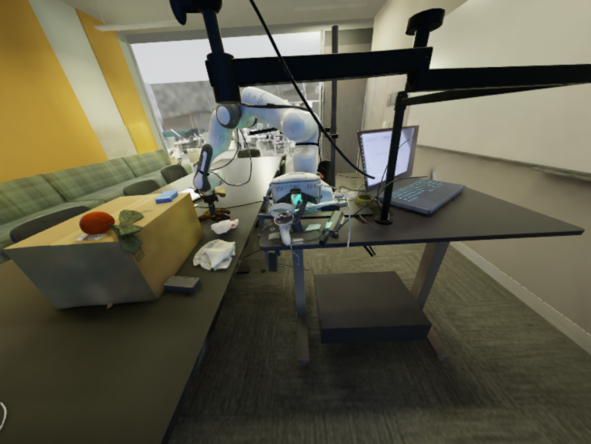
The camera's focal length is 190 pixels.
1. What's the camera depth reading for the vr controller at (281,221)?
Along the camera's viewing axis, the vr controller at (281,221) is 664 mm out.
2. Depth check: which is nearer the camera, the radish plush at (105,220) or the spot at (497,373)?
Between the radish plush at (105,220) and the spot at (497,373), the one that comes first in depth is the radish plush at (105,220).
3. camera to the grey block at (171,282) longer than camera to the white crumpled cloth at (219,256)?
no
4. Tell me which of the cardboard box at (50,262) and the spot at (375,372) sits nearer to the lens.
Checking the cardboard box at (50,262) against the spot at (375,372), the one with less depth is the cardboard box at (50,262).
5. what is the distance from camera to the spot at (252,408) minus the distance to the vr headset at (289,182)
Relative to the camera, the spot at (252,408) is deeper than the vr headset at (289,182) by 299 mm.
6. How big is the depth gap between the spot at (343,269) and the spot at (304,330)?
The spot at (343,269) is more remote from the camera than the spot at (304,330) by 637 mm.
